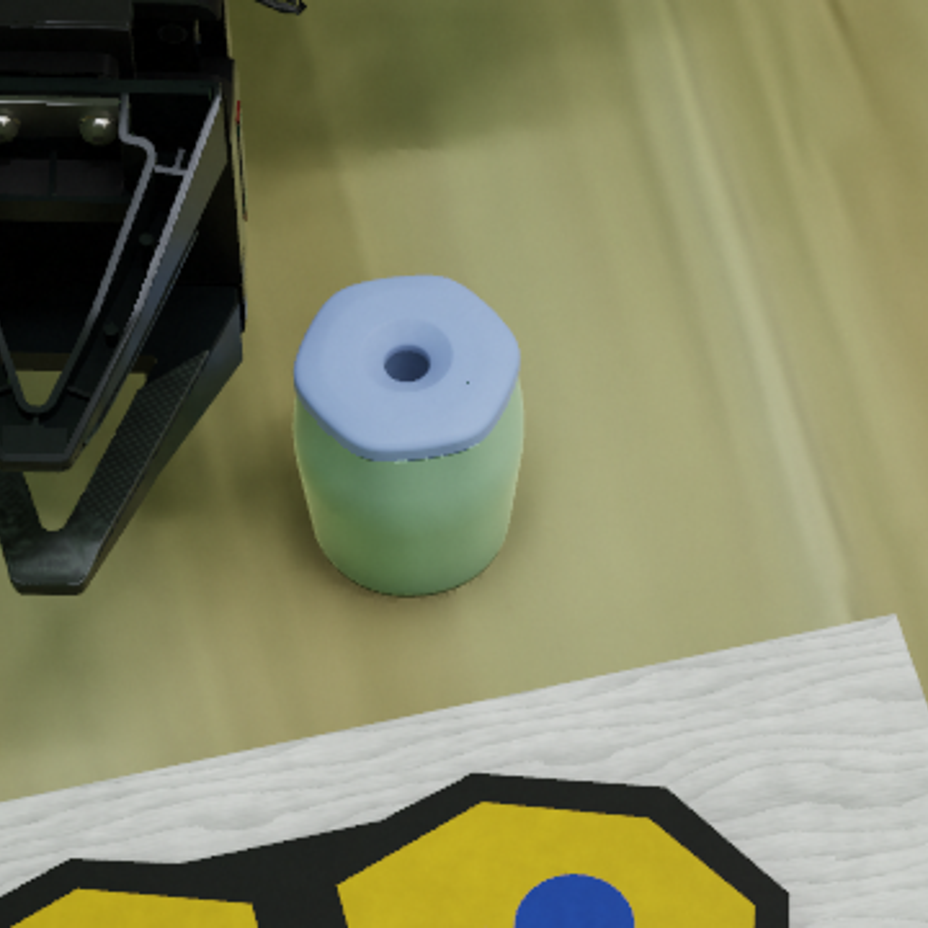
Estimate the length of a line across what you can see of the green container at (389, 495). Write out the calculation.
True size ≈ 4.4 cm
Edge pixels: (307, 501), (515, 486)
Size in pixels = √((515 − 307)² + (501 − 486)²) = 209 px
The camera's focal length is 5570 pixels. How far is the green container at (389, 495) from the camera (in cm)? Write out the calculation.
Depth = focal length × true size / size in pixels = 5570 × 4.4 / 209 = 117.3 cm
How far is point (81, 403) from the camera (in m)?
1.06
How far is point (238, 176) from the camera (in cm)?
111.1
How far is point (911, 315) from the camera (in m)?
1.23
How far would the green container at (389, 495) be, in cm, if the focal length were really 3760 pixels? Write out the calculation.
Depth = focal length × true size / size in pixels = 3760 × 4.4 / 209 = 79.2 cm
